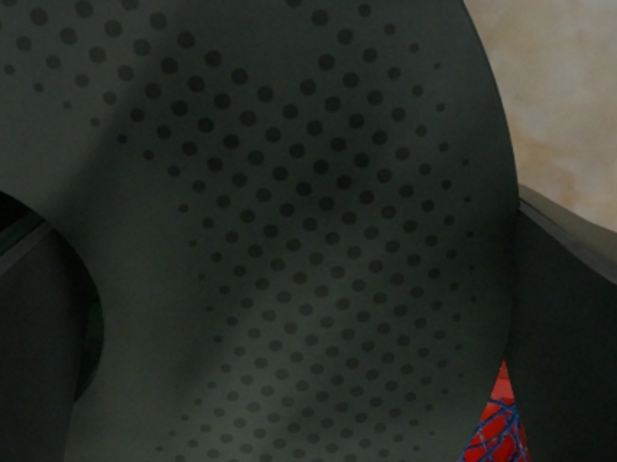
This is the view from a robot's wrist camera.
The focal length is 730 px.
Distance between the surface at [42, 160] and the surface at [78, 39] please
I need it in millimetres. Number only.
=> 20
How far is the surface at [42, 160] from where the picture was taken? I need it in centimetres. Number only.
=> 11.3
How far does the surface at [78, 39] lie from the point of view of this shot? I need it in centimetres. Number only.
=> 10.5
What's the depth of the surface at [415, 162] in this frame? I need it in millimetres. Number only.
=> 116
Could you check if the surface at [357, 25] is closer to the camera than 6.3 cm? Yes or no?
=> No.
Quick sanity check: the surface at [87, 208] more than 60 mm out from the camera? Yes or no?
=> Yes.
